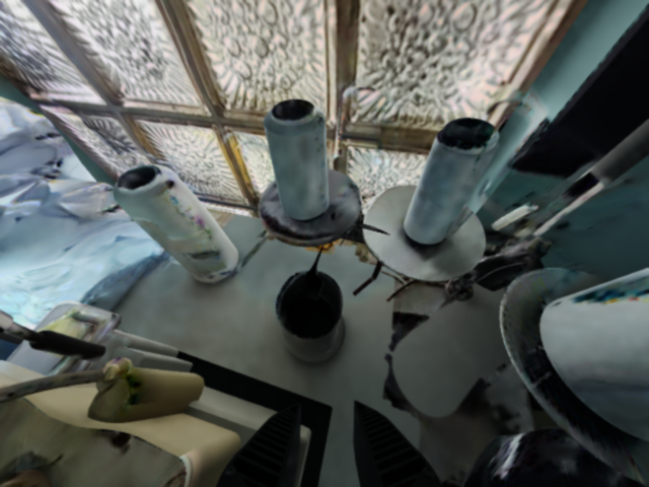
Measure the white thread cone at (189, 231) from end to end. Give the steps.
Physical size ≈ 17.2 cm
Edge pixels: (128, 170), (230, 272)
Apparent size = sqrt((230 - 128)^2 + (272 - 170)^2) = 144 px
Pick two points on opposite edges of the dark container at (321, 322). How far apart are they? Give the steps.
Physical size ≈ 7.5 cm
Edge pixels: (276, 315), (342, 299)
Apparent size = sqrt((342 - 276)^2 + (315 - 299)^2) = 68 px
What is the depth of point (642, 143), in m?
0.129
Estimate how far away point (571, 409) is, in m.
0.126
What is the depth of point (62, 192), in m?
0.269
